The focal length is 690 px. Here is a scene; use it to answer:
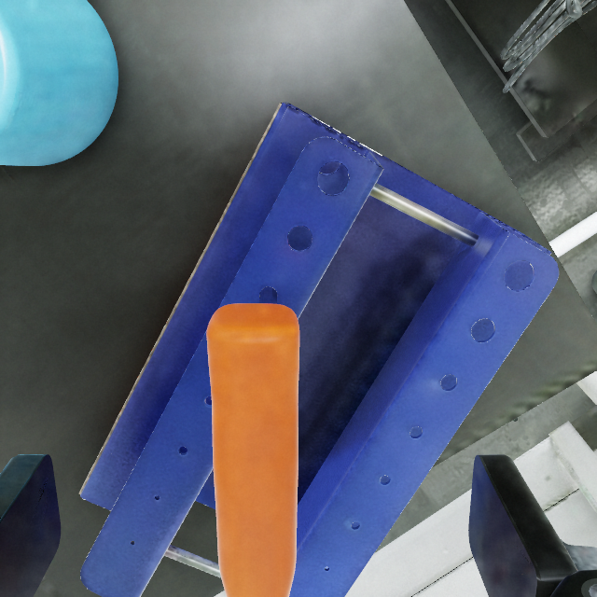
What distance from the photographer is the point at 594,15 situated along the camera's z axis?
118.1 cm

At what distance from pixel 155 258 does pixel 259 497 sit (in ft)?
0.60

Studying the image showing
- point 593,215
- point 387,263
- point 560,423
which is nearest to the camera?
point 387,263

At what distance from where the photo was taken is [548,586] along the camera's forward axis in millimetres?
104

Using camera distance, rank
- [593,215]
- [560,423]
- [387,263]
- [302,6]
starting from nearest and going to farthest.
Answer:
[302,6], [387,263], [593,215], [560,423]

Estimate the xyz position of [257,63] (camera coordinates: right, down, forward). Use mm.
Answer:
(-17, -96, 281)

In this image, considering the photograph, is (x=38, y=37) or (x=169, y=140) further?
(x=169, y=140)

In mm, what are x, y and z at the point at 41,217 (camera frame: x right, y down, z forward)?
(-112, -35, 299)

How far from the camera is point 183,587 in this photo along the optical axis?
0.36 m

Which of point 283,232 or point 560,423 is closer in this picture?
point 283,232

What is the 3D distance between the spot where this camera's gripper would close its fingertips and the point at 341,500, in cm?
10.4

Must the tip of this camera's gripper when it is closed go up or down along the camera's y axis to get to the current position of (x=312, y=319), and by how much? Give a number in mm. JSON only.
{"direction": "up", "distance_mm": 27}

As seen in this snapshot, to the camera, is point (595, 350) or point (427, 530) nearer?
point (595, 350)

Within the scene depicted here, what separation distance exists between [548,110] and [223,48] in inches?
39.91

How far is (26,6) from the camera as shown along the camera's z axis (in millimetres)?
219

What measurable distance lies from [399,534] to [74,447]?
1284mm

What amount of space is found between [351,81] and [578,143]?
1.09 metres

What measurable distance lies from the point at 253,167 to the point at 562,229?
1158mm

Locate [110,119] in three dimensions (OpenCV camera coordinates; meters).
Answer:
(-0.078, -0.075, 0.287)

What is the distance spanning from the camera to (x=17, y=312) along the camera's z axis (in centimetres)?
31.2

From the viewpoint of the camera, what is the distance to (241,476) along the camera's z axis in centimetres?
14.0

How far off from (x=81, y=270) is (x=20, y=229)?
1.23 inches

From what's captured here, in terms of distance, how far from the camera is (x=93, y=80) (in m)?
0.26

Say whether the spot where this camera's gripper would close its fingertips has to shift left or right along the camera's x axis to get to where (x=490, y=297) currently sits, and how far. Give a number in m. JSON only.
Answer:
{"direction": "right", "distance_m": 0.070}

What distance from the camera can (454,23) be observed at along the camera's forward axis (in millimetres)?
1184

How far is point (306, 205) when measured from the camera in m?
0.22

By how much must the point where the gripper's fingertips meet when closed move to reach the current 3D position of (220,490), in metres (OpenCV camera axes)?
(-0.009, 0.004, -0.012)
